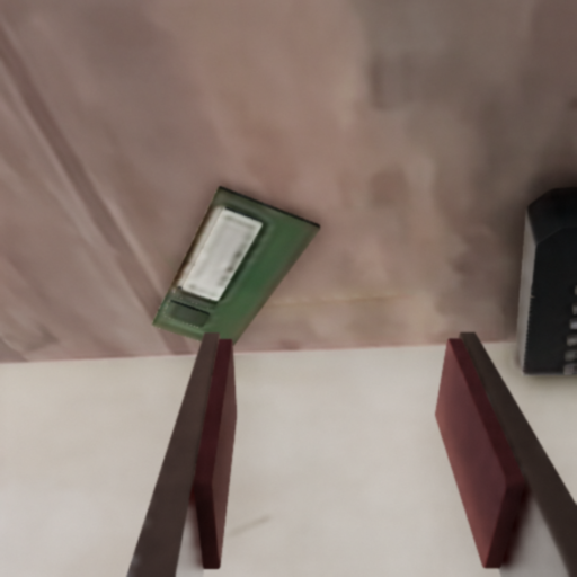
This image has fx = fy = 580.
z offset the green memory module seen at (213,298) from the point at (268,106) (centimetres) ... 5
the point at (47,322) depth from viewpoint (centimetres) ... 21
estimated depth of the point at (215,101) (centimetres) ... 14
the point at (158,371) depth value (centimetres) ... 22
